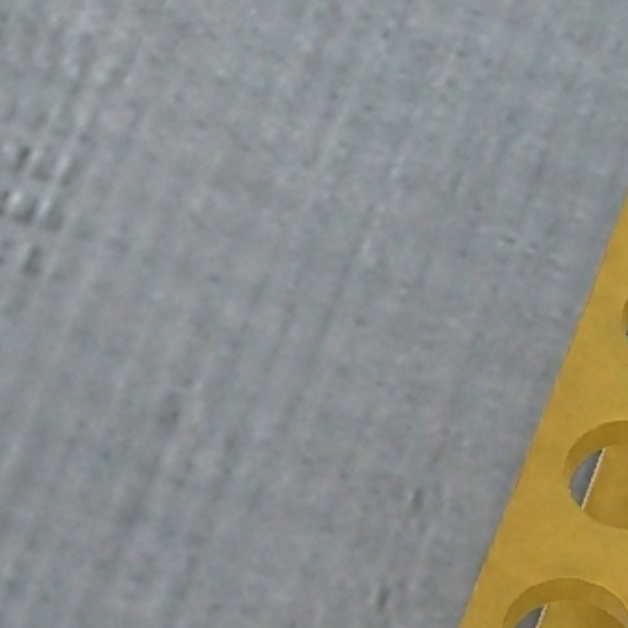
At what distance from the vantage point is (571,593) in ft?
1.981

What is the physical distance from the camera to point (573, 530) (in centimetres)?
60.3

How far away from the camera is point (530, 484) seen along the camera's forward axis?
60.9 centimetres

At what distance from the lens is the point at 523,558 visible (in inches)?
23.69

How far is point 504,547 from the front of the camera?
60.3 centimetres

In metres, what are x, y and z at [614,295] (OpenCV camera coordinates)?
(0.053, -0.003, 0.625)

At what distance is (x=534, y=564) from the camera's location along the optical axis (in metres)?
0.601

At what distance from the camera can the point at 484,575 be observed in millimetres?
601

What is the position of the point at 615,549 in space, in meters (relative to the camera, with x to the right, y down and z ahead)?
(0.051, 0.040, 0.601)

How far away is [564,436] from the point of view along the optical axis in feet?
2.010

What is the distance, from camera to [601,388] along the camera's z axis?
0.616 m
